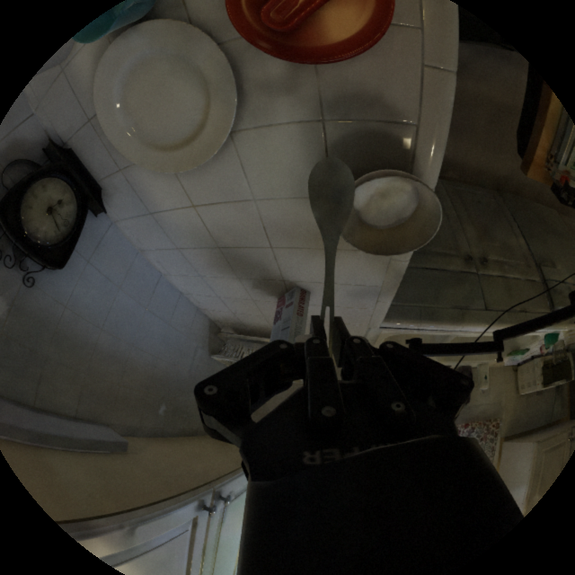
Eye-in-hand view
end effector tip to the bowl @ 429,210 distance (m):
0.196
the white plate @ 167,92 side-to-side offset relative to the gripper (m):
0.167 left
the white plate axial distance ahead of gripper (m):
0.066
